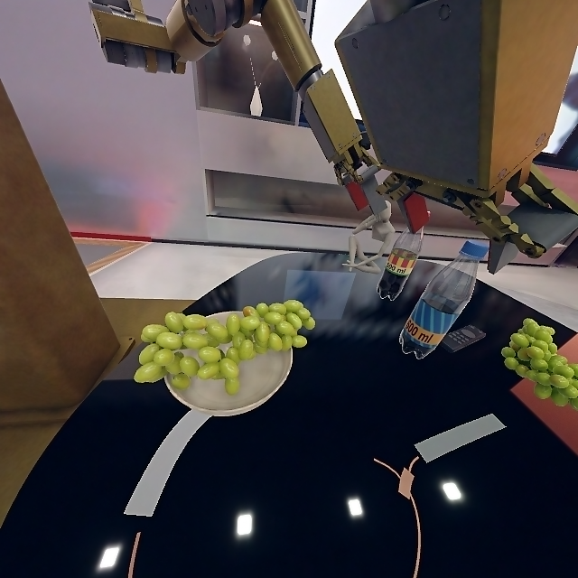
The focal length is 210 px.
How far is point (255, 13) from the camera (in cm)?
28.6
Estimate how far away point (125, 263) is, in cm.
131.3
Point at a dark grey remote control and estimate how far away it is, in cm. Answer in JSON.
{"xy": [461, 334], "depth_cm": 48.4}
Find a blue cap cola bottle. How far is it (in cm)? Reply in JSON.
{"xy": [421, 332], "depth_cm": 38.6}
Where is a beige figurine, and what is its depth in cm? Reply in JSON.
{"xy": [380, 220], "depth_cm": 68.0}
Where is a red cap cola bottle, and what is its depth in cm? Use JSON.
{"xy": [394, 280], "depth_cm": 55.3}
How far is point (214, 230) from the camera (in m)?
1.614
